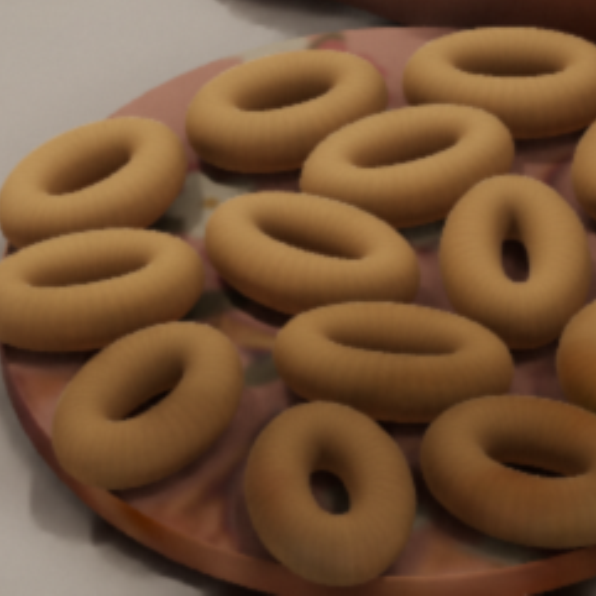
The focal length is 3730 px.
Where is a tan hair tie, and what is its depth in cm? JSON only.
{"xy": [280, 112], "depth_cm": 47.6}
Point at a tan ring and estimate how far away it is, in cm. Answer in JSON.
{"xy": [537, 515], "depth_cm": 42.0}
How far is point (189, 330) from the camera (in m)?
0.446
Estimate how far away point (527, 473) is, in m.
0.434
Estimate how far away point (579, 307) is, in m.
0.450
